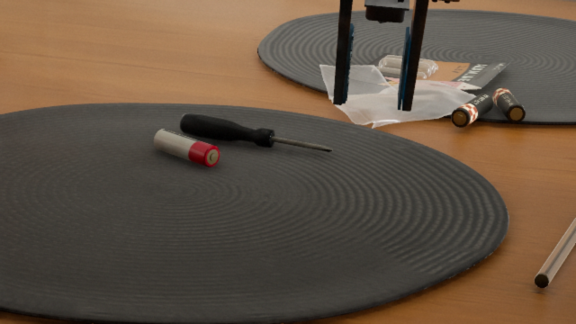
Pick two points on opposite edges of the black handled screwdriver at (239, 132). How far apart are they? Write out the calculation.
Physical span ≈ 10.5 cm
Edges: (180, 121), (330, 151)
Apparent span = √((330 − 180)² + (151 − 121)²) = 153 px
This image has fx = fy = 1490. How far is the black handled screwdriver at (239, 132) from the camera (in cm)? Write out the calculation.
Distance from the camera = focal length × physical span ÷ apparent span = 1490 × 10.5 ÷ 153 = 102.3 cm
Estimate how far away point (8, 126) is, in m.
1.010
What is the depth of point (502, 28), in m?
1.374
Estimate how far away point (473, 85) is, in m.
1.142
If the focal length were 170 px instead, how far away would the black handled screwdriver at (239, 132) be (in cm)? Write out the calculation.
Distance from the camera = focal length × physical span ÷ apparent span = 170 × 10.5 ÷ 153 = 11.7 cm
